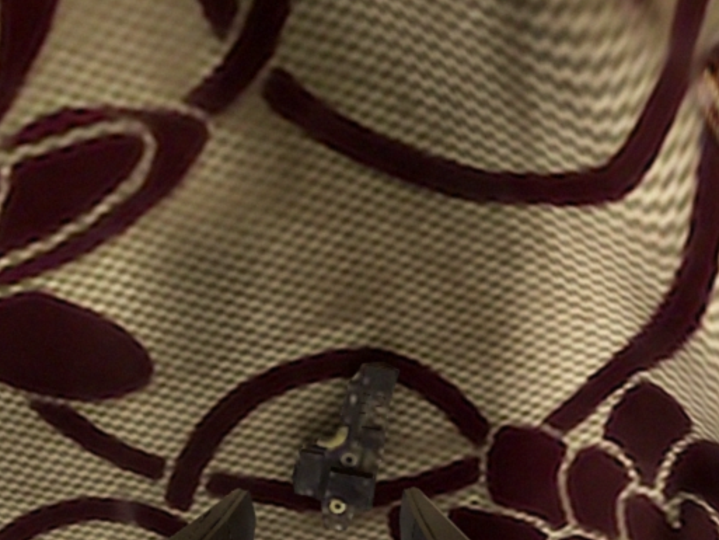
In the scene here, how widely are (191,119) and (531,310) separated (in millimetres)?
86

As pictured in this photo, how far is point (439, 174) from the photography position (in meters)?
0.110

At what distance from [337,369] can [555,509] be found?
0.068 meters

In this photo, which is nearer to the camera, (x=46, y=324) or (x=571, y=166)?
(x=571, y=166)

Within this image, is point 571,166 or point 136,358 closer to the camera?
point 571,166

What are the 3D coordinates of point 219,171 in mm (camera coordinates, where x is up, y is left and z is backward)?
(20, 30, -108)

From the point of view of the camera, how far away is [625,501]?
4.92 inches

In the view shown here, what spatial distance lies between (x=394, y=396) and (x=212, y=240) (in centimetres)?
5.7

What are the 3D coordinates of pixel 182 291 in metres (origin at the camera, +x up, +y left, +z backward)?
(-0.005, 0.040, -0.113)

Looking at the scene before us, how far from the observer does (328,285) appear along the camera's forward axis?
0.378 ft

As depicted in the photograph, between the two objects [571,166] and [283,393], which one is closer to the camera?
[571,166]

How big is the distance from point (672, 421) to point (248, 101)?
4.75 inches

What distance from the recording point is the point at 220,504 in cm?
8.6

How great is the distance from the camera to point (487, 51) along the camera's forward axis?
0.303ft

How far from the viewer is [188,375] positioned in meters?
0.117

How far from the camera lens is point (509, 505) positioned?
12.3 centimetres

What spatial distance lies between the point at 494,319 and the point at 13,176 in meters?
0.111

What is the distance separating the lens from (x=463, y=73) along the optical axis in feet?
0.324

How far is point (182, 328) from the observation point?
0.378ft

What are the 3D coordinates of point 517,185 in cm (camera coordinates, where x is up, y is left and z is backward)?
(1.7, -3.2, -10.6)

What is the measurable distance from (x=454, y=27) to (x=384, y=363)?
0.228 ft
